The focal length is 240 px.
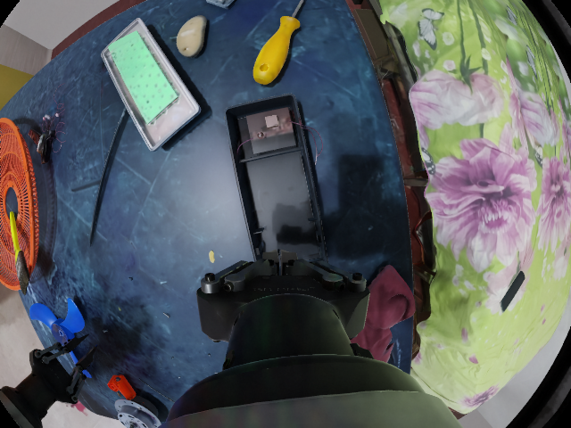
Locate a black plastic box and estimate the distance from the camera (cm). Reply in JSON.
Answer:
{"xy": [261, 156], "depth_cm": 24.1}

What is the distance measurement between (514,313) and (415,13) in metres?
1.068

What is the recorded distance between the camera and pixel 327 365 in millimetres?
36

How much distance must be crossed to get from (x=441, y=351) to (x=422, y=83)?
1.018 meters

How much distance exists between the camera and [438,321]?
2.383ft

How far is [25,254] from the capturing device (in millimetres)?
240

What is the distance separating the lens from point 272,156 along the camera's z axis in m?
0.252

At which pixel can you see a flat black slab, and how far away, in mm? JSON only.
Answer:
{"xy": [508, 299], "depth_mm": 486}

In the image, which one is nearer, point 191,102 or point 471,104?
point 191,102

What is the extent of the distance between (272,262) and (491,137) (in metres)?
0.642

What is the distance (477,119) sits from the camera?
0.440 metres

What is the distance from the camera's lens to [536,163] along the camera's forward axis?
41.8cm

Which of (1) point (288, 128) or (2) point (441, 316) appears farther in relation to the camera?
(2) point (441, 316)

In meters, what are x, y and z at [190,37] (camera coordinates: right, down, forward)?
(-0.116, -0.215, 0.214)

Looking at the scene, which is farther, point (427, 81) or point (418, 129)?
point (418, 129)

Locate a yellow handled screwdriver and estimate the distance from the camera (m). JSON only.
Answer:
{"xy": [271, 58], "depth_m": 0.213}

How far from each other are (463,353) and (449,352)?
0.287ft

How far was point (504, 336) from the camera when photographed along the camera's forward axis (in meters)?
0.504

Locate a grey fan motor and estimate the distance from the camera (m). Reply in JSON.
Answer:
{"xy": [139, 414], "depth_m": 0.245}

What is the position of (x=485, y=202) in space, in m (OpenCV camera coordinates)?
(0.565, -0.031, 0.494)

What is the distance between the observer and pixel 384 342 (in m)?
0.240
